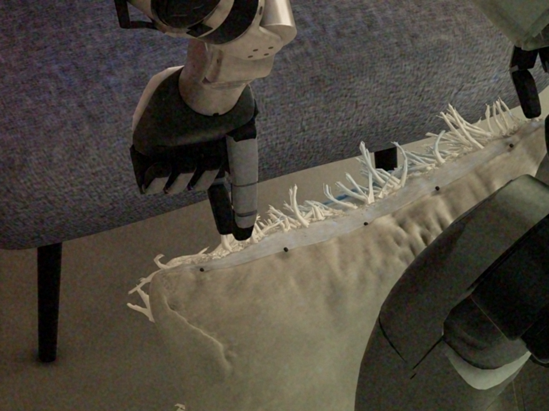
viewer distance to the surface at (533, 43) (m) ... 1.40
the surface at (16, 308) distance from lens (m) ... 2.27
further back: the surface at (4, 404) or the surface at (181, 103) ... surface at (4, 404)
